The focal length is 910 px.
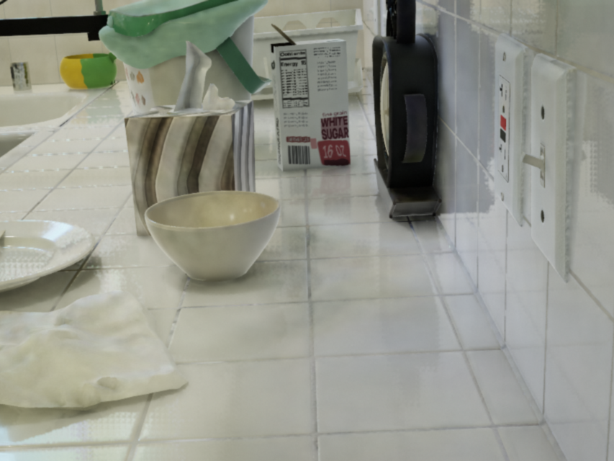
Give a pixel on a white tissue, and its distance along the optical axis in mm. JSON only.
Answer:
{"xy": [197, 74], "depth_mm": 987}

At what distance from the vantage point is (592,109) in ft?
1.450

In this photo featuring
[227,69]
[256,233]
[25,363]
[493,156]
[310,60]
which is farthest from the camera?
[227,69]

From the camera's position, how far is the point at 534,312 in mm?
576

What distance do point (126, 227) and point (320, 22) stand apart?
4.292 ft

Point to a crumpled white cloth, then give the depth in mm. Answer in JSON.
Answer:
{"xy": [110, 348], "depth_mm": 683}

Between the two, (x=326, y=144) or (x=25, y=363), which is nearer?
(x=25, y=363)

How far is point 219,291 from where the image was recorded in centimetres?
81.0

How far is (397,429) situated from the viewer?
1.856 ft

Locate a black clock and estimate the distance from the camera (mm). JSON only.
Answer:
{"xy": [411, 124], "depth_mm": 907}

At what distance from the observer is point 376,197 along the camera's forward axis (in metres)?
1.088

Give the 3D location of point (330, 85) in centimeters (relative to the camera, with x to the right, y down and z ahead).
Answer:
(3.2, -19.5, 121.8)

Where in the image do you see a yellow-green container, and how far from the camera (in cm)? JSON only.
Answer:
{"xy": [75, 74], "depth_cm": 207.2}

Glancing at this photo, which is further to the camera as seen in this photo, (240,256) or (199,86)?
(199,86)

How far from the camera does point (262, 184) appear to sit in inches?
46.21

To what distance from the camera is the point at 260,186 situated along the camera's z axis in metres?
1.163

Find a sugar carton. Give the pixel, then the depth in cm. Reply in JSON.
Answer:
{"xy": [319, 140], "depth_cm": 123.5}

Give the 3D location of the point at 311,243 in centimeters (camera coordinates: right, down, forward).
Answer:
(0.4, 1.3, 93.1)

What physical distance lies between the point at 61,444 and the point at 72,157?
0.886 m

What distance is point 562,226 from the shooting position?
491 mm

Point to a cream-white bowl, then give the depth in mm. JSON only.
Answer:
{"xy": [182, 225], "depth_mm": 885}

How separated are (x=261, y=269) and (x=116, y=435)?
0.313 m

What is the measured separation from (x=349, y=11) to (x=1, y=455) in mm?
1715
